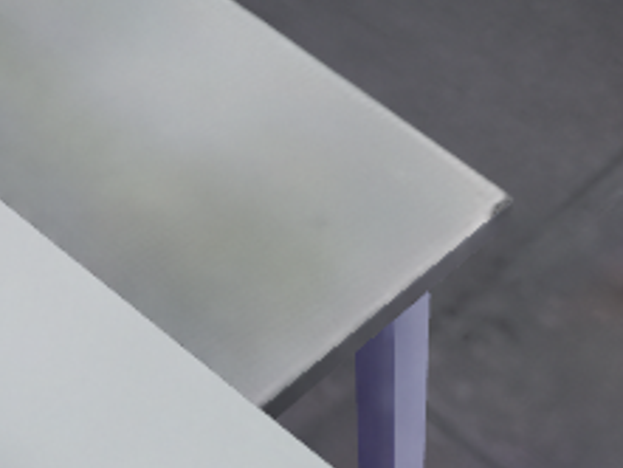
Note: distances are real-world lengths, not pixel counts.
1. Say how far the spot at (x=204, y=162) is from the spot at (x=60, y=111). A rough figure will do. Reply in plain English.
The distance separating the spot at (x=204, y=162) and the spot at (x=60, y=111) is roughly 8 cm.
2. How far off is the spot at (x=159, y=9) from the spot at (x=122, y=249)? A rough figure will do. Reply in plain English.
The distance separating the spot at (x=122, y=249) and the spot at (x=159, y=9) is roughly 15 cm.
3. Depth estimate for the spot at (x=97, y=40), please. A rough figure will do. Reply in plain English.
The spot at (x=97, y=40) appears at a camera distance of 82 cm.
